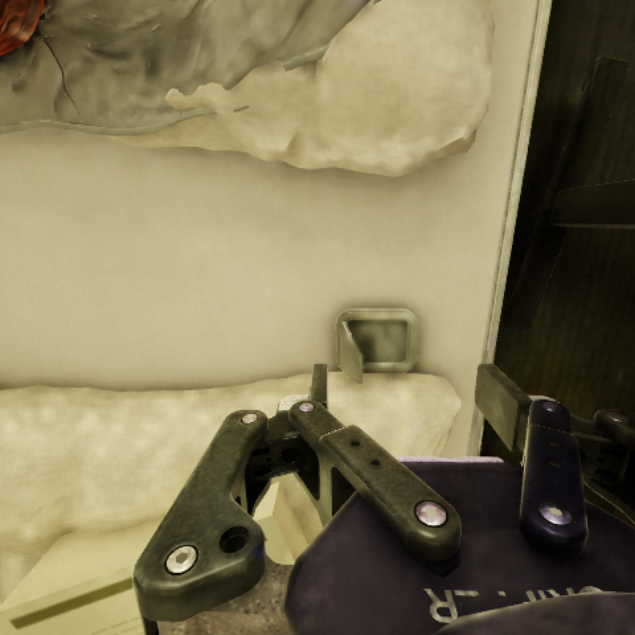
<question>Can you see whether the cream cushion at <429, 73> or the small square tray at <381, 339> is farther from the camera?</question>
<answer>the small square tray</answer>
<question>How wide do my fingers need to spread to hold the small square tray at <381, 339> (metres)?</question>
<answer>0.051 metres</answer>
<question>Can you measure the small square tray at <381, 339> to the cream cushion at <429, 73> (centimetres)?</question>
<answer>14.1 centimetres</answer>
